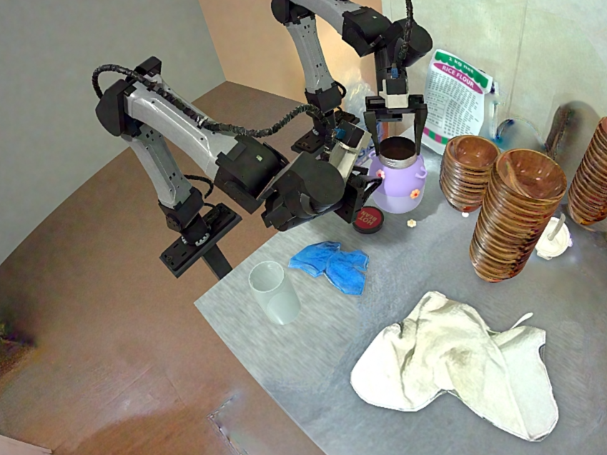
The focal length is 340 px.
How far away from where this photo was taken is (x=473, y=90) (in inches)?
27.49

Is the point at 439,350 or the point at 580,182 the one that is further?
the point at 580,182

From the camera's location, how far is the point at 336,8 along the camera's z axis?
0.555m

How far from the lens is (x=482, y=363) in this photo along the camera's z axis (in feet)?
1.545

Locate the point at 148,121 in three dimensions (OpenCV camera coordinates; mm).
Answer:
(-224, -153, 446)

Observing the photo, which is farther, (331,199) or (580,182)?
(580,182)

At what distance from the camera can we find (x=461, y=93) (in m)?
0.726

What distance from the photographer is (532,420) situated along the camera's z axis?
0.399 metres

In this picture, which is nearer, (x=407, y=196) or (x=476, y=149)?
(x=407, y=196)

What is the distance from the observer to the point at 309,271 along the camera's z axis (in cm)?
67.7

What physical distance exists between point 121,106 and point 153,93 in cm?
5.5

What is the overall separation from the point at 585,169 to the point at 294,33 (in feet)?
2.339

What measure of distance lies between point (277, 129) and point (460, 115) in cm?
58.0

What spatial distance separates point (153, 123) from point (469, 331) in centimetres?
59.3

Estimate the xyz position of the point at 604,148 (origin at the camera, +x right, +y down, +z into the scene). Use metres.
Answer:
(0.564, -0.155, 0.460)

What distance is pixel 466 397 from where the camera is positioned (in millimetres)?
448

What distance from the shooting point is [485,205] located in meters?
0.481
